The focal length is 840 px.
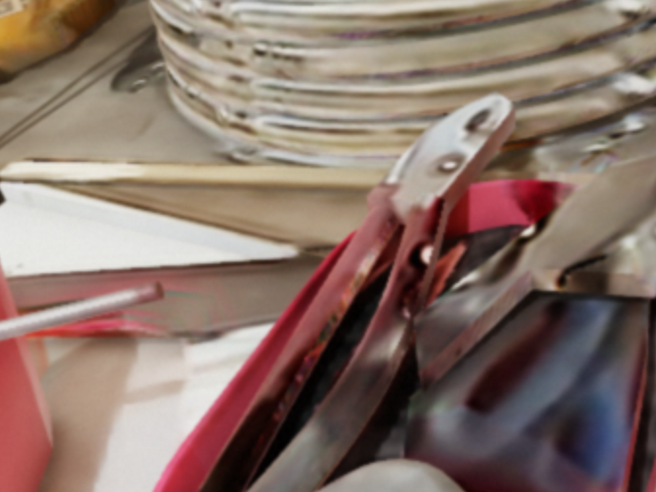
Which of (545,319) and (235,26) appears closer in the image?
(545,319)

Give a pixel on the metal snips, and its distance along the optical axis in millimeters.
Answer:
(588,245), 238 millimeters

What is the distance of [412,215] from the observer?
0.261 meters

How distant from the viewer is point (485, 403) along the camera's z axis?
209 millimetres

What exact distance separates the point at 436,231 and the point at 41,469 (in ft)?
0.544

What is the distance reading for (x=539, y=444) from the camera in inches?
7.54

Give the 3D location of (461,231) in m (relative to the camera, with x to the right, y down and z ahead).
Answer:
(0.047, -0.005, 0.293)

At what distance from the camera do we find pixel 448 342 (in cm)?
21.9

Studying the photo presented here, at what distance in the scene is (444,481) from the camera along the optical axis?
0.529 ft

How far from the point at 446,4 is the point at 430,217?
127 millimetres

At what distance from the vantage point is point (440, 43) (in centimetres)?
35.6

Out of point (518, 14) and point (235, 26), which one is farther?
point (235, 26)

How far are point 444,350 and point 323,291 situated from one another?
0.171ft

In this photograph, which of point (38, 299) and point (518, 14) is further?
point (38, 299)

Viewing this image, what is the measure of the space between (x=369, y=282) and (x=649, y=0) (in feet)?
0.601

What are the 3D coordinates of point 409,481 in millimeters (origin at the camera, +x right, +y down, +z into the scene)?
(16, 46, 163)

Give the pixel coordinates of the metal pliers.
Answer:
(426, 176)

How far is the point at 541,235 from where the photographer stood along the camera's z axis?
24.6cm

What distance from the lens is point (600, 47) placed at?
360mm
